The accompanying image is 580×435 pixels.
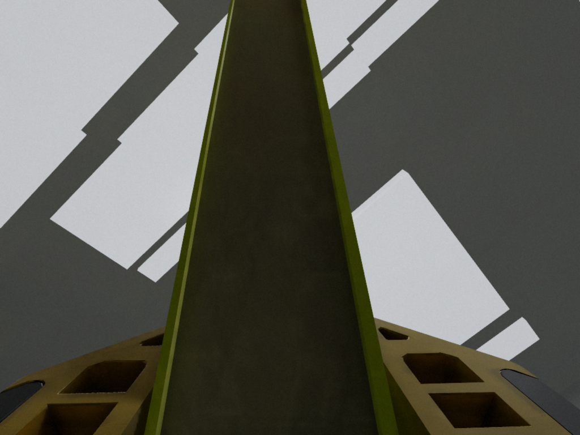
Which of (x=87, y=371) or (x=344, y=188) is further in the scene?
(x=344, y=188)

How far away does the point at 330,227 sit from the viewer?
8.5 centimetres

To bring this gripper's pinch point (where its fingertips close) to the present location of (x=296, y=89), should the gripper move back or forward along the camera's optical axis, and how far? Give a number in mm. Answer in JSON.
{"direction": "forward", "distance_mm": 32}

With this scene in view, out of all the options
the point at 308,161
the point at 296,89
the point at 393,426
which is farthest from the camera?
the point at 296,89

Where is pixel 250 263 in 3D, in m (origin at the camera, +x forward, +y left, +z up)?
(0.077, 0.009, -0.010)

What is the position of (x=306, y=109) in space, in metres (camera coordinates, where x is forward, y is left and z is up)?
(0.118, -0.005, 0.036)

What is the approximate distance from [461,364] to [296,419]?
1.33 inches

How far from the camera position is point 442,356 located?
0.071 m

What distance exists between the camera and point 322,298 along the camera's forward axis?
7.2 centimetres

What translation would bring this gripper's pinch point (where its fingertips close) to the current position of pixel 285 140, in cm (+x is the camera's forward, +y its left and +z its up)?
(1.2, -0.2, 5.4)

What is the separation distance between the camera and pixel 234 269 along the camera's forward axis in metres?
0.076

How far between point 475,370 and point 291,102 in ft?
0.306

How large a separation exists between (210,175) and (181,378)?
2.04 inches

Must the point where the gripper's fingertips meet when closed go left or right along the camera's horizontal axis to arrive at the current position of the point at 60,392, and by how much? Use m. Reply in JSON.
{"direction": "left", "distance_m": 0.035}

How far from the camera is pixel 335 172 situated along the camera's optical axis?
0.308 feet

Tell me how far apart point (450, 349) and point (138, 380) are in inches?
2.38

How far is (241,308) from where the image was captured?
2.75 inches

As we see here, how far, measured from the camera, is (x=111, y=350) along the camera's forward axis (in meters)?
0.073

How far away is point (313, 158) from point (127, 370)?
0.069 meters

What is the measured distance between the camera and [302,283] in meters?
0.074

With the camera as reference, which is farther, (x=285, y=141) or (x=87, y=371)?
(x=285, y=141)

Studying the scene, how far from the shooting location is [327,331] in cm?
6.8

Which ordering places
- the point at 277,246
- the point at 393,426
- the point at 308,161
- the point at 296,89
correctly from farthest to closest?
the point at 296,89 → the point at 308,161 → the point at 277,246 → the point at 393,426

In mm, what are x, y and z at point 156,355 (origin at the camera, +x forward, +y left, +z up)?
(71, 27, -28)

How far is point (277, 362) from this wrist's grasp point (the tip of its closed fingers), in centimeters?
3.1

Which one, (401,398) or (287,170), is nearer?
(401,398)

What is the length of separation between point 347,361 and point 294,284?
1.8 cm
